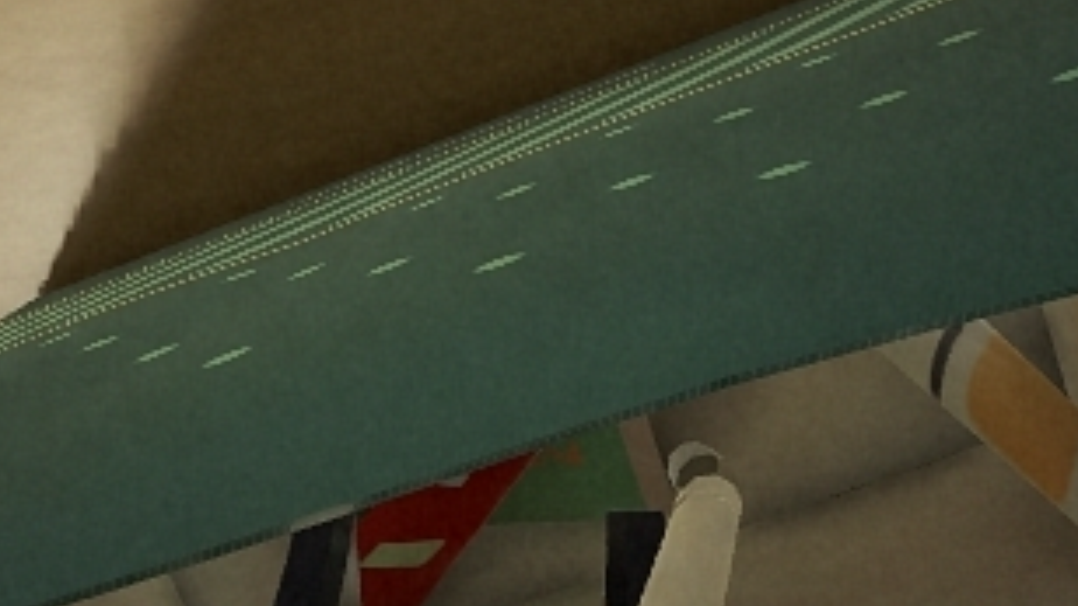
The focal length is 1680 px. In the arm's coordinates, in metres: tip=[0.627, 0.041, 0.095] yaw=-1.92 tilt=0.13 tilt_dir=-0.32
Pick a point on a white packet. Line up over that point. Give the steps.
White packet: pixel (988, 376)
Going straight down, the gripper lands at: (509, 326)
Offset right in the picture ≈ 0.091 m
Offset up in the picture ≈ -0.006 m
Picture right, in the arm's axes = (cos(yaw), sin(yaw)) = (cos(-1.92), sin(-1.92)) = (-0.342, -0.940)
Picture up, in the arm's axes = (-sin(yaw), cos(yaw)) = (0.940, -0.342)
Move = offset right · picture right + offset up · picture up = 0.091 · (-0.342, -0.940) + (-0.006) · (0.940, -0.342) = (-0.037, -0.083) m
Target = tip + move = (0.627, 0.041) + (-0.037, -0.083) = (0.590, -0.042) m
Length of the move = √((-0.037)² + (-0.083)²) = 0.091 m
Already lined up (within 0.02 m)? 0.091 ≥ 0.02, so no
